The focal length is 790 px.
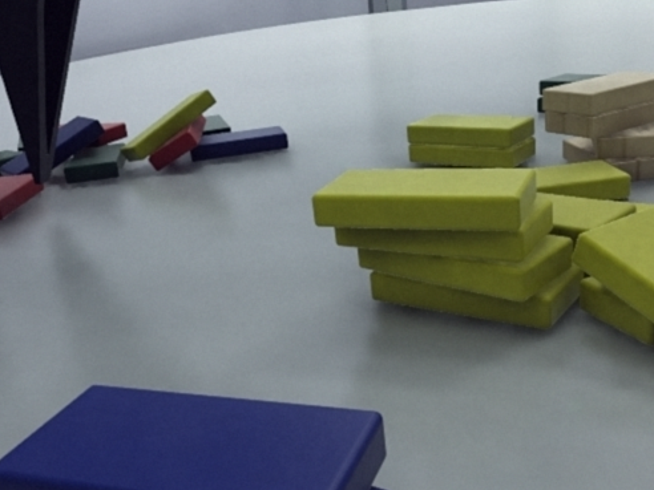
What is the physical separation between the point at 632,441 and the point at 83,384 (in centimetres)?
10.3

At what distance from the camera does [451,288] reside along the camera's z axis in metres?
0.17

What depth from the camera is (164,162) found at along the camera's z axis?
0.33m

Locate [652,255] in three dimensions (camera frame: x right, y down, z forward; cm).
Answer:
(6.0, 0.2, 14.3)

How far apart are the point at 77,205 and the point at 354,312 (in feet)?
0.52

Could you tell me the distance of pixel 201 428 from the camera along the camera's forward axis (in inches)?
3.70

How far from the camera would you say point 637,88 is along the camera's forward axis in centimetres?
24.8

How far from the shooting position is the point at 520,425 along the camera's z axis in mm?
126

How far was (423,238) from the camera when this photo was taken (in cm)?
16.0

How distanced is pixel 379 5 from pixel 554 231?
1.46 meters

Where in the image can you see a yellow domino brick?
(612, 254)

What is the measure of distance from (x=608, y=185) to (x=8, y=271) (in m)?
0.17

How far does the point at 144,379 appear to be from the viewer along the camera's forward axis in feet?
0.52

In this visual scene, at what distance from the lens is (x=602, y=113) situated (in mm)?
244

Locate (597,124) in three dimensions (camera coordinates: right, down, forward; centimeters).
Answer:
(8.3, -3.7, 24.2)
